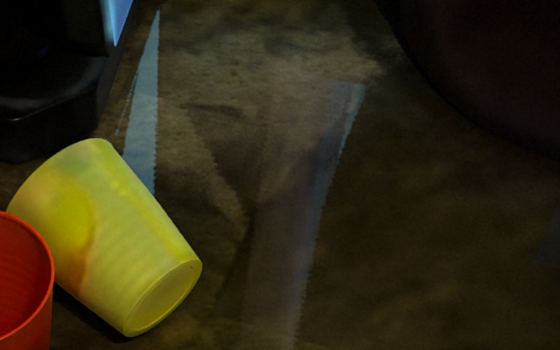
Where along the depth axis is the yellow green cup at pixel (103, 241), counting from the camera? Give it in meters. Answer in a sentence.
The camera is 0.531 m from the yellow green cup at pixel (103, 241).
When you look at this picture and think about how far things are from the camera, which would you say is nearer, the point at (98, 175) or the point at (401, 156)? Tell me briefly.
the point at (98, 175)
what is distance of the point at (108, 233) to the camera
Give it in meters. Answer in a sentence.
The camera is 0.532 m from the point at (108, 233).
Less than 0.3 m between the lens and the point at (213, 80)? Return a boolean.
false
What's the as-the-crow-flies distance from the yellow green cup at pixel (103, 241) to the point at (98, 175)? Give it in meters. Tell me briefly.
approx 0.036 m
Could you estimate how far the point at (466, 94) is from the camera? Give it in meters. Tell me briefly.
Looks like 0.708 m.
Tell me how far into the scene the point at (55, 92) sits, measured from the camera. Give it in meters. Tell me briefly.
Close to 0.628 m.
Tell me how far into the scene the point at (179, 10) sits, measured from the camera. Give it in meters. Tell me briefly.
About 0.750 m from the camera.
